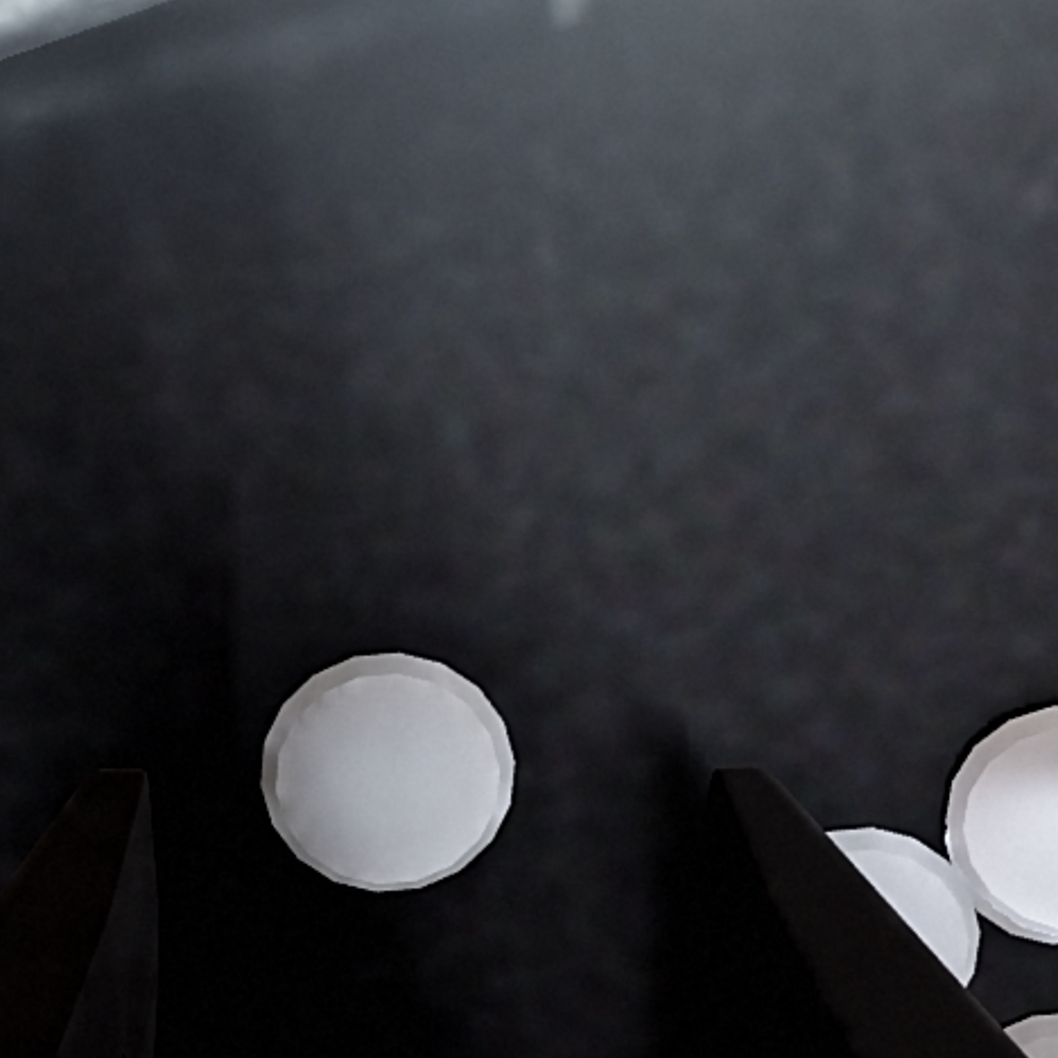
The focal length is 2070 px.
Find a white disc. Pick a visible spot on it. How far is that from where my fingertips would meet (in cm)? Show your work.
Where the fingertips would meet: at (427, 850), depth ≈ 11.7 cm
White disc: at (342, 762), depth ≈ 12.9 cm
Ahead = object depth - fingertip depth = 12.9 - 11.7 = 1.2 cm
Right of the fingertips ≈ -0.5 cm
Down from the fingertips ≈ -0.2 cm
Distance = sqrt(ahead^2 + right^2 + down^2) = sqrt(1.2^2 + (-0.5)^2 + (-0.2)^2) = 1.3 cm
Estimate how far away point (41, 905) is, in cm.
9.6
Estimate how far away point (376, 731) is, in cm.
12.9
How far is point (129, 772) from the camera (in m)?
0.111
